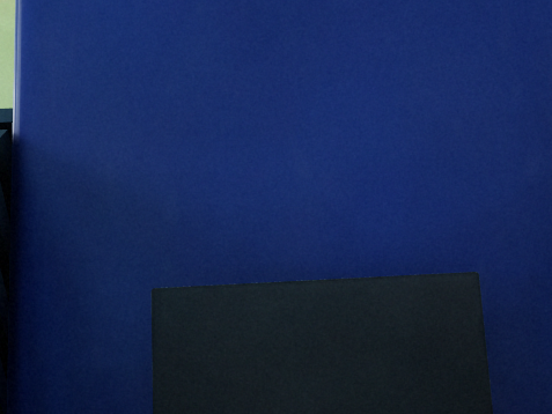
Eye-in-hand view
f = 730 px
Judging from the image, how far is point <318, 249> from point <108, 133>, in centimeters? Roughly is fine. 2
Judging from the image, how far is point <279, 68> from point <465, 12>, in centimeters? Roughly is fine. 2
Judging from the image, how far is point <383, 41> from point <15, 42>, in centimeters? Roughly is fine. 3
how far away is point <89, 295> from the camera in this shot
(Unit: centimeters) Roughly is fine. 6
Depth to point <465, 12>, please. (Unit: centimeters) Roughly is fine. 7
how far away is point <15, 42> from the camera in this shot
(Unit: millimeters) 69
